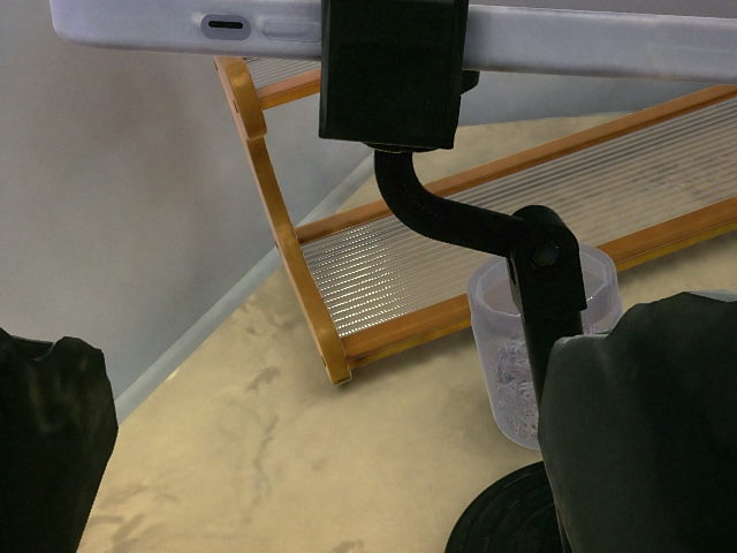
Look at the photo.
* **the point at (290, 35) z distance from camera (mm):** 145
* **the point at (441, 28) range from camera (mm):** 135
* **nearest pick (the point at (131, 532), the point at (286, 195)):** point at (131, 532)
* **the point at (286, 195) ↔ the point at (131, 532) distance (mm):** 363
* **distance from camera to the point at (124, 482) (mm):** 409
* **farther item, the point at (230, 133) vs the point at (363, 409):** point at (230, 133)
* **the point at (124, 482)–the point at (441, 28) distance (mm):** 343
